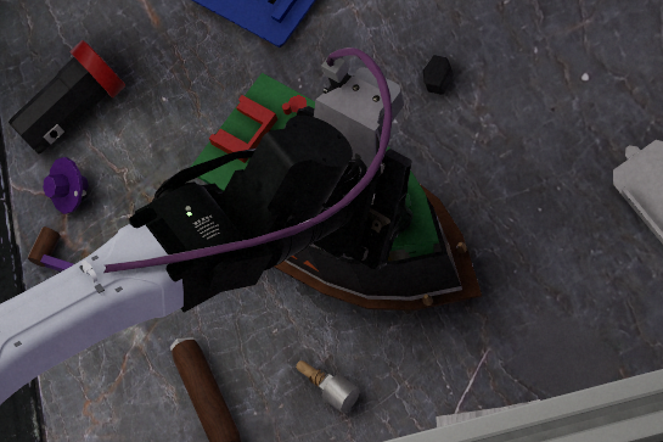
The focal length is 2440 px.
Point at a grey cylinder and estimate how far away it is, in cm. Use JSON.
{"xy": [346, 396], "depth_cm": 215.7}
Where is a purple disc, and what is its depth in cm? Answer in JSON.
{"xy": [59, 184], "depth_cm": 227.7}
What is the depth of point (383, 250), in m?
1.985
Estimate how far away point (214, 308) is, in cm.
224.1
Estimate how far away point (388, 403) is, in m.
2.174
